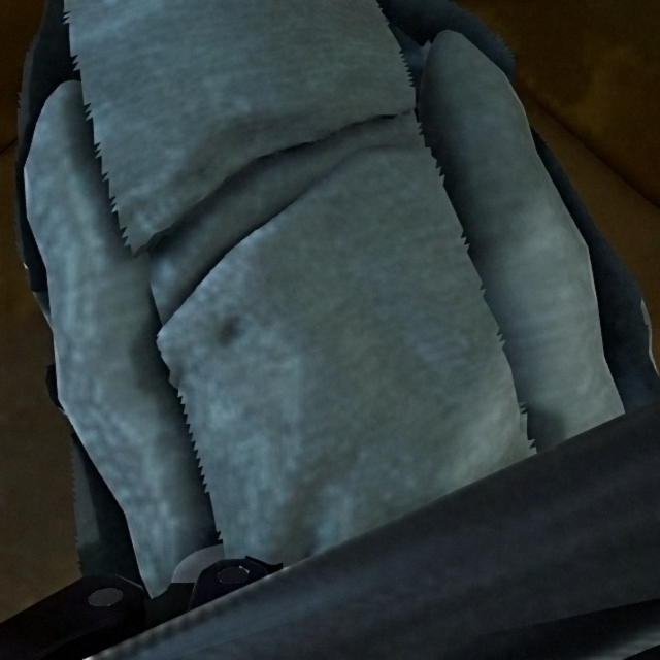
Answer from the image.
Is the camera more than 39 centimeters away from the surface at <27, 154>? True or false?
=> false
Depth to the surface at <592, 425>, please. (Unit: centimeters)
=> 15.5 centimeters
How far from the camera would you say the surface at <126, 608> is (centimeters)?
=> 11.2 centimeters
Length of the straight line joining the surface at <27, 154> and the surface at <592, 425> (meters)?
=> 0.131 meters
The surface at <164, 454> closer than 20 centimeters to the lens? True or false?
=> true
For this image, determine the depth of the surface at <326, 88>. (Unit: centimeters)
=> 13.0 centimeters
